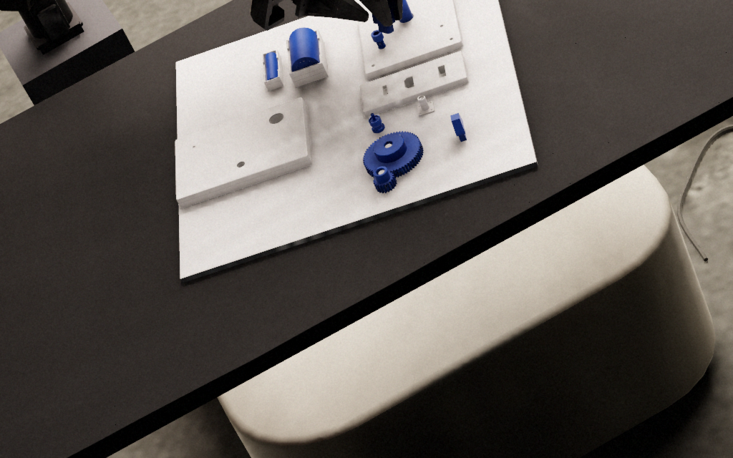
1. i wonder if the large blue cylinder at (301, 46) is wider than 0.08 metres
No
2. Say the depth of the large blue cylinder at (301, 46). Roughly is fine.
2.2 metres
